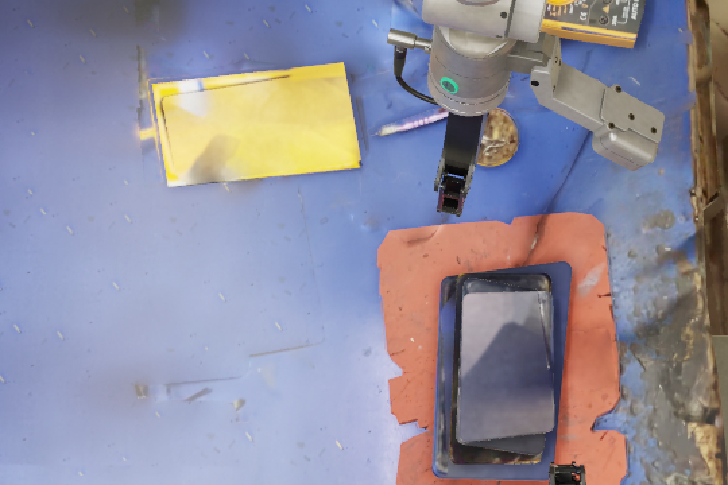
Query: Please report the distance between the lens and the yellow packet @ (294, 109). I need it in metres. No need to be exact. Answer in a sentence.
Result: The yellow packet @ (294, 109) lies at roughly 1.5 metres from the camera.
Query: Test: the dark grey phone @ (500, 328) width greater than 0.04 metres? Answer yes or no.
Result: Yes
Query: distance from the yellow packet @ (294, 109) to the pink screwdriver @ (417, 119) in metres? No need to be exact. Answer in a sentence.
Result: The distance from the yellow packet @ (294, 109) to the pink screwdriver @ (417, 119) is 0.1 metres.
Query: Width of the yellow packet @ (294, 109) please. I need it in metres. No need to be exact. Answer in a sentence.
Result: A grasp on the yellow packet @ (294, 109) requires a jaw opening of about 0.1 metres.
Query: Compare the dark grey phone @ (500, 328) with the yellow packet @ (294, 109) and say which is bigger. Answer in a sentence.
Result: Of the two objects, the dark grey phone @ (500, 328) and the yellow packet @ (294, 109), the larger is the yellow packet.
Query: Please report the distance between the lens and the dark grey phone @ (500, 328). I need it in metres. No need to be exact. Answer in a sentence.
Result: From the viewpoint of this photo, the dark grey phone @ (500, 328) is 1.4 metres away.
